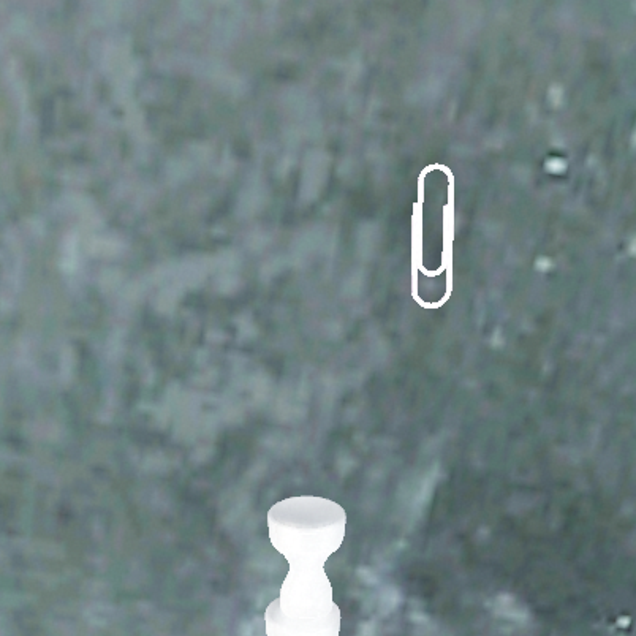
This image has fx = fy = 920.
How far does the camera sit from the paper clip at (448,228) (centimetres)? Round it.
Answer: 18 centimetres
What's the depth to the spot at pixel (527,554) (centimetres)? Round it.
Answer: 19 centimetres
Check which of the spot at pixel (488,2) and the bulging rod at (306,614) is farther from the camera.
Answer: The spot at pixel (488,2)
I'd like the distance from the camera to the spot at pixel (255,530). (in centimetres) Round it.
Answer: 19 centimetres
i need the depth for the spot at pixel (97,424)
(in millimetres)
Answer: 183 millimetres
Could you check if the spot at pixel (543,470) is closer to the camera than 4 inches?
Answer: No
